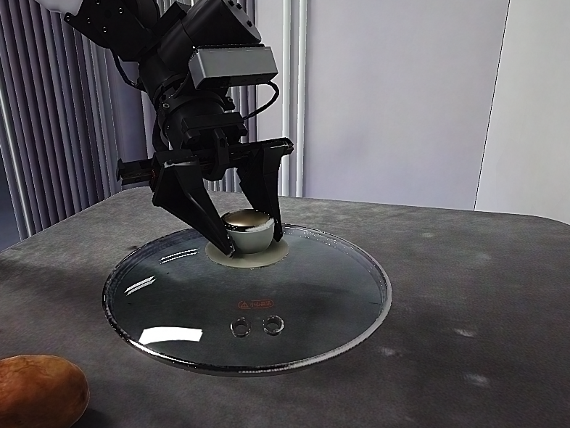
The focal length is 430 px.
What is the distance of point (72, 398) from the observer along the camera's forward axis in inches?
10.67

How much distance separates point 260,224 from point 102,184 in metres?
1.521

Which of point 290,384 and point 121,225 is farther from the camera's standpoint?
point 121,225

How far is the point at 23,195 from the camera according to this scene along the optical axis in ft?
5.796

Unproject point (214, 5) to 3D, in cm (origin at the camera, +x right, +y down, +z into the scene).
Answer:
(-5.8, -17.1, 34.5)

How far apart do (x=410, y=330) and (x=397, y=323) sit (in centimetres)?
1.5

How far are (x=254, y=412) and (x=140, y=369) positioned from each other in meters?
0.106

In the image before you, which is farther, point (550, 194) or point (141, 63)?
point (550, 194)

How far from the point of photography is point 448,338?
40.0 centimetres

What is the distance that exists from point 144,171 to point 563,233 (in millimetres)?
599

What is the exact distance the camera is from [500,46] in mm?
1220

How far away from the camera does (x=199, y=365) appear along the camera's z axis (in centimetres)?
25.6

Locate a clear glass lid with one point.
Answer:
(316, 277)

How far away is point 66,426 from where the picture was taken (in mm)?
270

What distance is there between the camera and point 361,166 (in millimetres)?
1418

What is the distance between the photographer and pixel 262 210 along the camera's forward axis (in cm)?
36.8

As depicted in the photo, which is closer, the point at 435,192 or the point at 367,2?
the point at 367,2

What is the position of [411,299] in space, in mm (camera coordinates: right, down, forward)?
(133, 91, 461)
